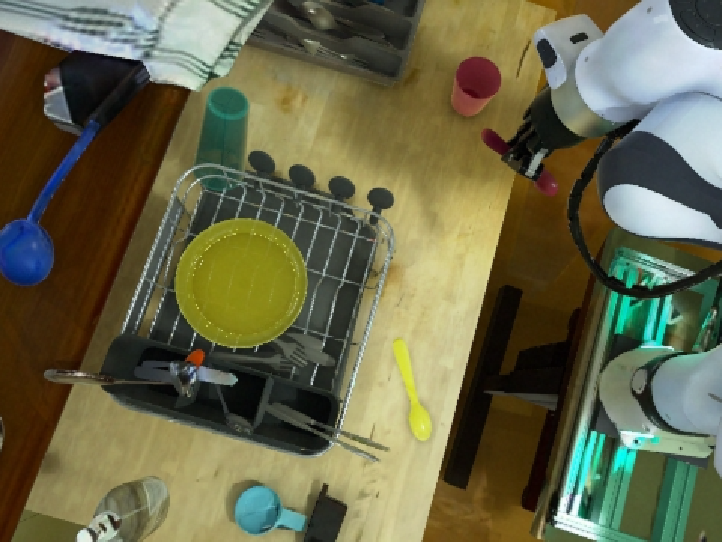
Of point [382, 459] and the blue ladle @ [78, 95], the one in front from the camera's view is the blue ladle @ [78, 95].
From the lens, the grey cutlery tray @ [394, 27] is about 40.3 inches away.
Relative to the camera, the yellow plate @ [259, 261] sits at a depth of 34.3 inches.
